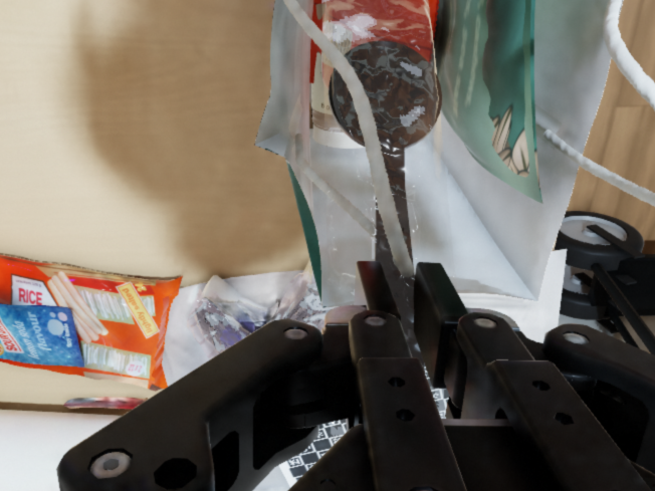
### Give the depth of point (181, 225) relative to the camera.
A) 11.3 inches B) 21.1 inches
B

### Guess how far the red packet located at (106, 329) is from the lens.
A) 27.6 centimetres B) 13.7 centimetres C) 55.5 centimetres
C

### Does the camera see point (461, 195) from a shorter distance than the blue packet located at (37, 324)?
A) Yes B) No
A

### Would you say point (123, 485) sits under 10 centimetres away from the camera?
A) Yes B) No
A

